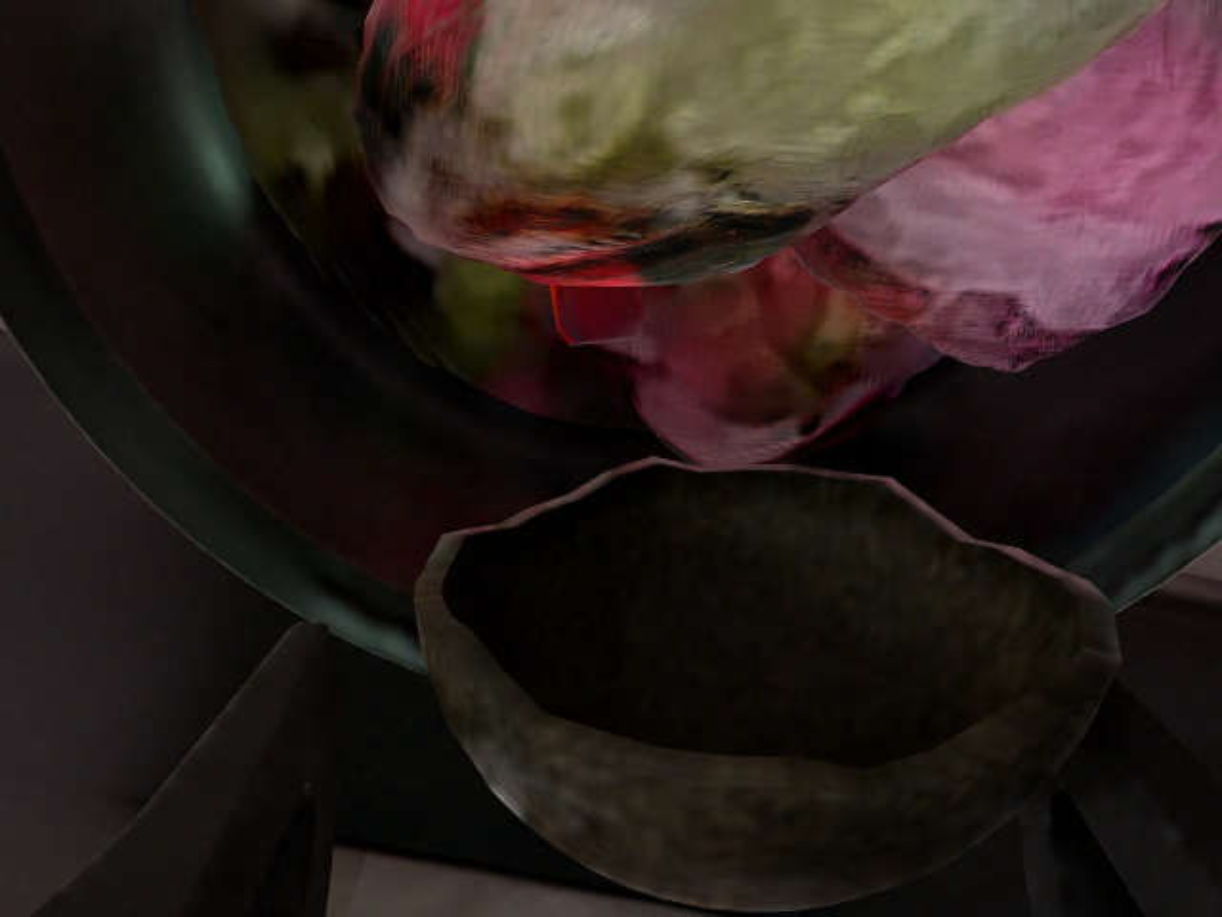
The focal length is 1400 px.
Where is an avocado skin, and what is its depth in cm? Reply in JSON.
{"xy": [806, 698], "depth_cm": 15.0}
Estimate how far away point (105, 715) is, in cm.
22.7
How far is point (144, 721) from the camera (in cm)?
22.8
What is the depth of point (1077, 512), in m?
0.232
